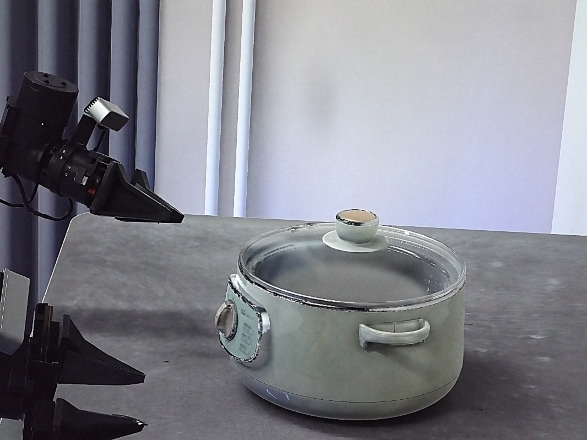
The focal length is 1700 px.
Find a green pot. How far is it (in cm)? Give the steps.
Pixel: (355, 356)
Opposite edges: (218, 332), (463, 353)
Apparent size = √((463 − 218)² + (353 − 332)²) = 246 px
True size ≈ 25.3 cm
Depth = focal length × true size / apparent size = 1700 × 25.3 / 246 = 174.8 cm
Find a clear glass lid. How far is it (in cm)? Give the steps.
Pixel: (326, 250)
Opposite edges: (238, 258), (462, 258)
Apparent size = 462 − 238 = 224 px
True size ≈ 23.5 cm
Depth = focal length × true size / apparent size = 1700 × 23.5 / 224 = 178.3 cm
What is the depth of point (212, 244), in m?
2.19
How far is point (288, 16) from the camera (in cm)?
289.1
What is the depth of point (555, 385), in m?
1.85
